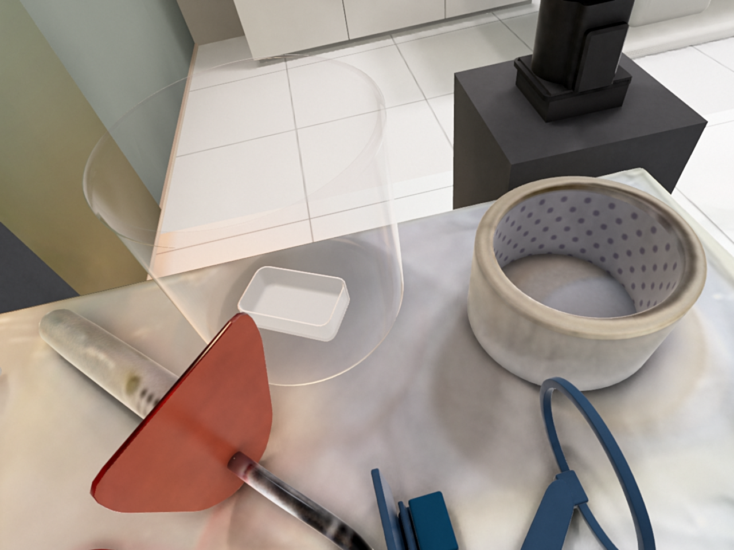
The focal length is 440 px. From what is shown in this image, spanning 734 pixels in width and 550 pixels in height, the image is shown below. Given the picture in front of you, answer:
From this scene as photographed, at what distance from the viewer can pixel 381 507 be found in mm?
151

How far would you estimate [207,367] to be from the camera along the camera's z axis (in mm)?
141

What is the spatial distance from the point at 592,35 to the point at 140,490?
33.9cm

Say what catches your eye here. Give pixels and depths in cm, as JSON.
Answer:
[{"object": "beige tape roll", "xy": [508, 330], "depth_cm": 18.8}, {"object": "blue ring holder", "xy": [541, 531], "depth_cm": 16.2}, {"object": "curing light", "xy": [225, 442], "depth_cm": 16.7}]

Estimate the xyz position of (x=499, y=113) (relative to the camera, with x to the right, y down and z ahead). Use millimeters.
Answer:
(104, -128, 348)

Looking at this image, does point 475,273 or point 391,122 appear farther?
point 391,122

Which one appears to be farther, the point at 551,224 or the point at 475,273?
the point at 551,224

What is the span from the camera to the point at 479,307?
20.5 cm

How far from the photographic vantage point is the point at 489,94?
367 millimetres

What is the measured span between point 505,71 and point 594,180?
220mm

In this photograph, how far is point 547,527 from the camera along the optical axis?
6.40 inches

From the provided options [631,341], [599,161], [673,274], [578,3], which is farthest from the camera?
[599,161]

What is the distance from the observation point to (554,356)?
0.181 meters

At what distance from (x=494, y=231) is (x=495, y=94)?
0.216 m

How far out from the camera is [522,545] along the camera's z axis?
161 millimetres

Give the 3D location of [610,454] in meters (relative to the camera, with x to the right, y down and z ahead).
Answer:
(0.068, 0.050, 0.123)

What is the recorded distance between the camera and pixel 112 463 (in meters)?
0.121

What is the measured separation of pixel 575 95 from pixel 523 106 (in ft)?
0.136
